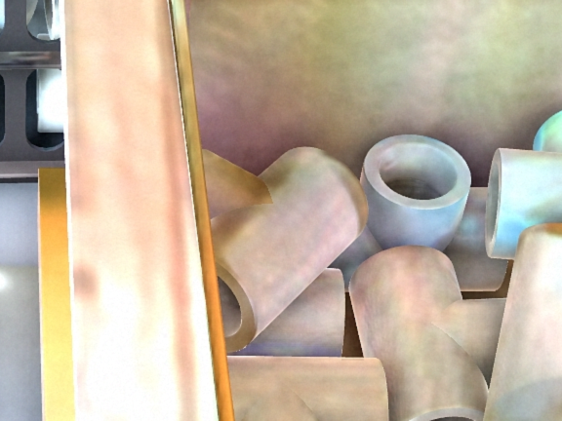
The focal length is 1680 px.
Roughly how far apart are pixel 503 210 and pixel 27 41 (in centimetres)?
15.6

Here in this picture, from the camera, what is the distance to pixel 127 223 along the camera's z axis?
0.743ft

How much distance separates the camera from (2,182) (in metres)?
0.566

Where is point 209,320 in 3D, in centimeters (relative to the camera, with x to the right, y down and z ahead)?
(-0.9, 1.4, 21.9)

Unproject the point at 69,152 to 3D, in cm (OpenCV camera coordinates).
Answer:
(-3.0, -0.8, 23.4)

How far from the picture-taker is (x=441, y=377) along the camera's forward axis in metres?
0.481

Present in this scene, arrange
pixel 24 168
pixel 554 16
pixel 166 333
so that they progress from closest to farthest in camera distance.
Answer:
1. pixel 166 333
2. pixel 554 16
3. pixel 24 168

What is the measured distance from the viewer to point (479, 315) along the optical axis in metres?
0.499

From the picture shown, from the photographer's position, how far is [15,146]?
21.85 inches

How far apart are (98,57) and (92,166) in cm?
2.2

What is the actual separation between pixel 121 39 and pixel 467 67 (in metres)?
0.272

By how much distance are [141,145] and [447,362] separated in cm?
26.3

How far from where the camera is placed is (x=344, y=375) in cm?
47.8

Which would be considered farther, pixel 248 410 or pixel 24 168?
pixel 24 168

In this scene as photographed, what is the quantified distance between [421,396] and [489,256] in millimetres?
56

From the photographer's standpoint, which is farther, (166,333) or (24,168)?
(24,168)

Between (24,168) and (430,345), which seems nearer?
(430,345)

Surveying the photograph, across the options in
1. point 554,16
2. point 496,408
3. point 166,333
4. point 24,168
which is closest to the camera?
point 166,333

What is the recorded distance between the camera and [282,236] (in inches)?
18.42

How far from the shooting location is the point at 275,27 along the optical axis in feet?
1.607

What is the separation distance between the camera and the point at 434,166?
0.529 metres

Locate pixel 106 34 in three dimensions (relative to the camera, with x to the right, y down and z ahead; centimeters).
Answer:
(-2.6, -2.6, 25.2)

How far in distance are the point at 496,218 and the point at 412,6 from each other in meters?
0.076
